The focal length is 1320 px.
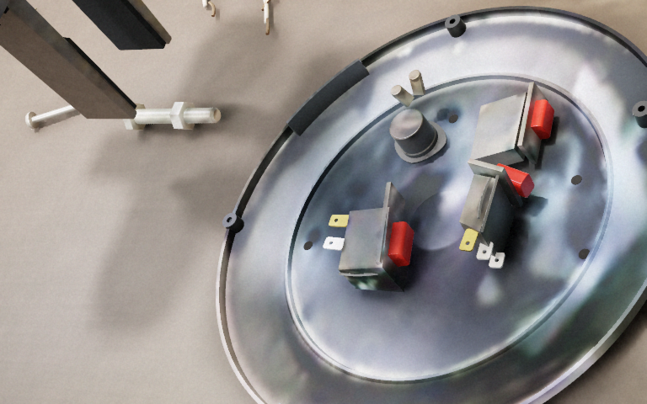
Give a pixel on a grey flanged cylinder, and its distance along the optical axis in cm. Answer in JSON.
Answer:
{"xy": [414, 142], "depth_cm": 53.3}

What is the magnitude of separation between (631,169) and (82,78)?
23.7cm

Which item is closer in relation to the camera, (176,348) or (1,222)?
(176,348)

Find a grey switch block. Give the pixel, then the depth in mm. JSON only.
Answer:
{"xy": [385, 234], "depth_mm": 500}

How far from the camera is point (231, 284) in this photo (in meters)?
0.55

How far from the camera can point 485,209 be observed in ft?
1.57

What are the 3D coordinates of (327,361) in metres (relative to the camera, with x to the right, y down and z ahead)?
(0.001, 0.061, 0.507)

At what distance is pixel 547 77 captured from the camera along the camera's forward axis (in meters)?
0.53

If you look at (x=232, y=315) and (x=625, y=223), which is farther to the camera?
(x=232, y=315)

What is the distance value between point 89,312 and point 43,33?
0.13m

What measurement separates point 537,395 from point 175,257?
0.679 feet

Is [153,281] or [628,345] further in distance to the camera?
[153,281]

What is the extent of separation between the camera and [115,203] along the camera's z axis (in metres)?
0.64

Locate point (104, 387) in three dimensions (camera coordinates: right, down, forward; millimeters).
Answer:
(-94, 80, 570)

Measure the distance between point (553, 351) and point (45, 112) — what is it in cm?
34.9

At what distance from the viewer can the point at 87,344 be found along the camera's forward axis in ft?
1.94

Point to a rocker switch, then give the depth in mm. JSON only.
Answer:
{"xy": [532, 114], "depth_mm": 509}

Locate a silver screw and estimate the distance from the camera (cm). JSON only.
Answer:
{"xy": [32, 121], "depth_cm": 69.4}

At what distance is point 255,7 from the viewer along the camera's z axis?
0.66 meters

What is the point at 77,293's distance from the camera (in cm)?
61.3

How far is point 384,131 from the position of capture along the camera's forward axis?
56.2 centimetres

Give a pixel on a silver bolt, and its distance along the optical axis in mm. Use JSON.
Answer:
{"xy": [187, 116], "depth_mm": 626}
